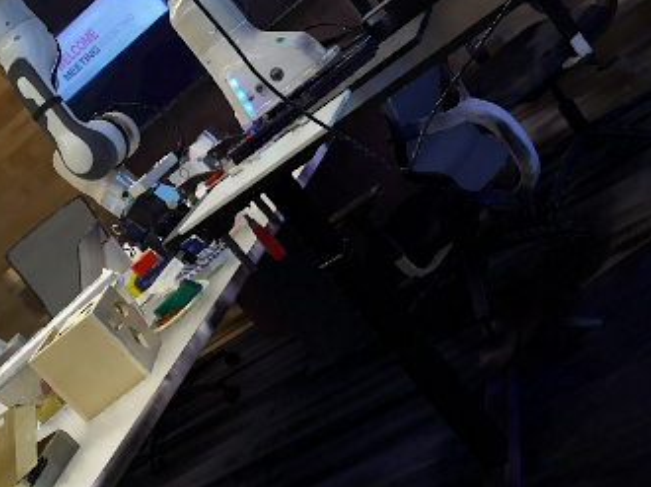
**Let me know whether the wooden shape sorter box @ (87,385) exceeds 0.3 m in width. (Y/N)**
N

**closest to cam between the wooden shape sorter box @ (87,385) and the chair @ (529,77)?**
the wooden shape sorter box

